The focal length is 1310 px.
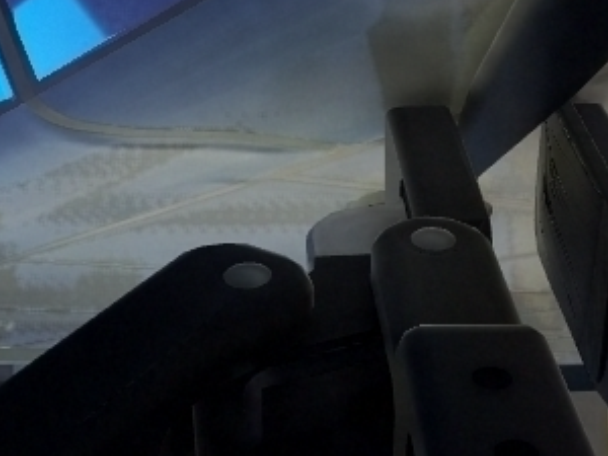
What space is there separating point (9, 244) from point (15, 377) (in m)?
0.170

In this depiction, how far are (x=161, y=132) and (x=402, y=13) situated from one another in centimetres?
5.6

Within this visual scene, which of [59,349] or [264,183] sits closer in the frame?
[59,349]

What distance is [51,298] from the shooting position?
0.379 meters

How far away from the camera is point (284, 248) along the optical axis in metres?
0.286

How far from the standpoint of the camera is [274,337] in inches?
4.54

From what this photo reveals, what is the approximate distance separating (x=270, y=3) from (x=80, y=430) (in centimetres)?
4.4

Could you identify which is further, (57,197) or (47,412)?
(57,197)

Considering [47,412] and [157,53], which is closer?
[47,412]

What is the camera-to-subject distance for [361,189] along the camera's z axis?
0.220m

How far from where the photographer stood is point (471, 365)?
0.100 m

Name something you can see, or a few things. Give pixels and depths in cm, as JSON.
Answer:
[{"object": "fork", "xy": [580, 27], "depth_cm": 12.0}]

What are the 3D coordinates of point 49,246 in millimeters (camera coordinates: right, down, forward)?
(-54, 4, 278)

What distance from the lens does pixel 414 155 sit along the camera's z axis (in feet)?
0.494

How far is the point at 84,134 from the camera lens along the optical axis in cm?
16.7

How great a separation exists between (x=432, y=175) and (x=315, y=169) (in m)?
0.057

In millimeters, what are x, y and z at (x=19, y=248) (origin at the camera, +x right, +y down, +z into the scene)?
(-60, 4, 277)

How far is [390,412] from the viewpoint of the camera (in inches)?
5.04
